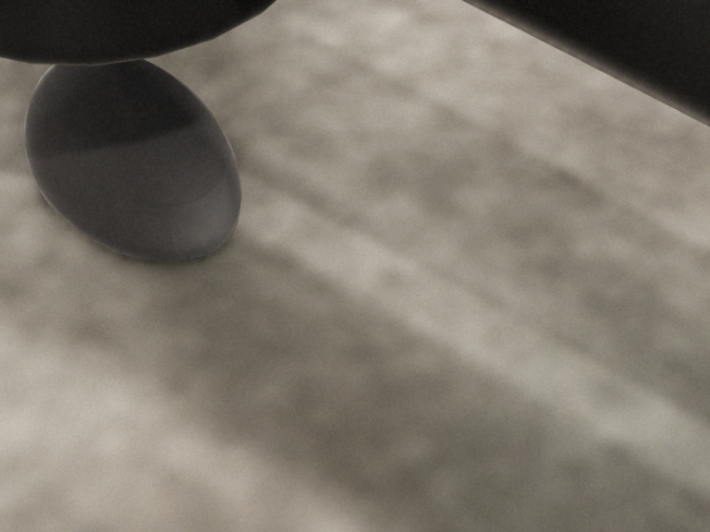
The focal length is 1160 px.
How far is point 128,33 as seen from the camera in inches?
7.89

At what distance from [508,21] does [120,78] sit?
139mm

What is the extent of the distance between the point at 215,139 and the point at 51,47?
7.3 centimetres

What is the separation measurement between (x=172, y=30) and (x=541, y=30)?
0.074 metres

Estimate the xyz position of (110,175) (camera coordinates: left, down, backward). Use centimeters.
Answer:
(5.5, -2.1, -26.0)

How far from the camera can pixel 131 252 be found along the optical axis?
0.885 ft

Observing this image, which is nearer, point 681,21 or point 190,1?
point 681,21

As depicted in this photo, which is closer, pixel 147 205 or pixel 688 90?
pixel 688 90

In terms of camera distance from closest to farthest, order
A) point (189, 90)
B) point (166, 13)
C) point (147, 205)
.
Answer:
point (166, 13) → point (147, 205) → point (189, 90)

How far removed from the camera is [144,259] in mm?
271

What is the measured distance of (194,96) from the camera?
0.918 ft

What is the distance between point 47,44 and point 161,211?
0.216 ft

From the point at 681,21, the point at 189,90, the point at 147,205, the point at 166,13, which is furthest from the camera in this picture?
the point at 189,90

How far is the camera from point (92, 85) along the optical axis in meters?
0.276

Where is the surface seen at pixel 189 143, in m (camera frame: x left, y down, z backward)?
(0.038, -0.028, -0.265)

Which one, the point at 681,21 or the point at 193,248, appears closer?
the point at 681,21

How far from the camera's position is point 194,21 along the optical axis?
20.4 cm

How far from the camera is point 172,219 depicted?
0.857ft

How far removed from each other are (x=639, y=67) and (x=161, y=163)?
13.7 centimetres

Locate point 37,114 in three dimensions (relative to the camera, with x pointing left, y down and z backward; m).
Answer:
(0.075, -0.036, -0.275)

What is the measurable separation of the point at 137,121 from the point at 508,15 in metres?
0.129

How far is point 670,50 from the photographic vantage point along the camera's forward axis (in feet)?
0.477

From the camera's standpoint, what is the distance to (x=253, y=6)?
21.1 centimetres
